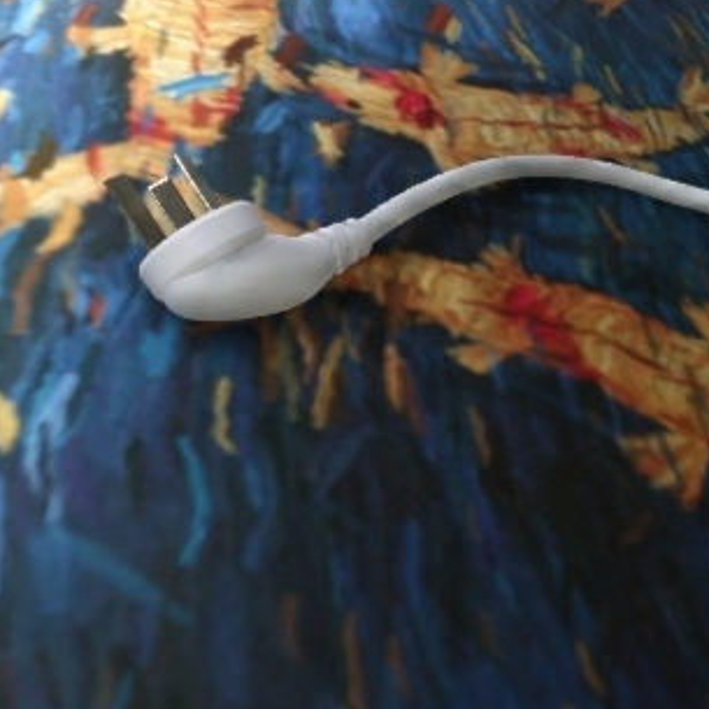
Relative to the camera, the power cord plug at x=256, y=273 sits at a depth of twenty-seven centimetres.
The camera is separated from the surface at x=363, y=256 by thirty-two centimetres.
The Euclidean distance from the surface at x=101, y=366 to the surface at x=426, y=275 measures ten centimetres.
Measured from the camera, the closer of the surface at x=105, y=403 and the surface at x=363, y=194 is the surface at x=105, y=403.
